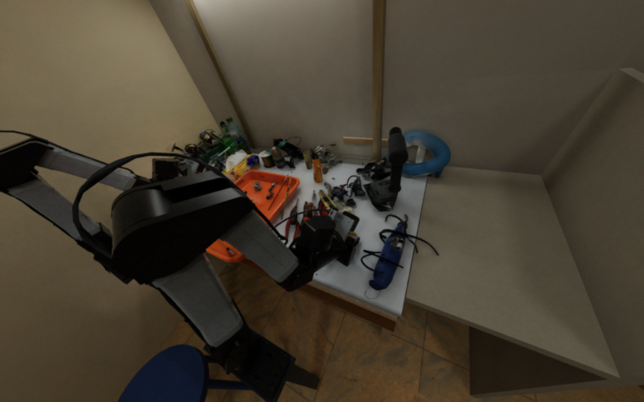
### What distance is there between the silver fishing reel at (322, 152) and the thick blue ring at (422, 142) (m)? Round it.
0.39 meters

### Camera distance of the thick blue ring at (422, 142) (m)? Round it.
0.70 meters

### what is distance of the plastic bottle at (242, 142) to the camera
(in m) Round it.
1.07 meters

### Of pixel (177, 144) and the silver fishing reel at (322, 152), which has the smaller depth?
The silver fishing reel at (322, 152)

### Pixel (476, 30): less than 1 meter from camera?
Yes

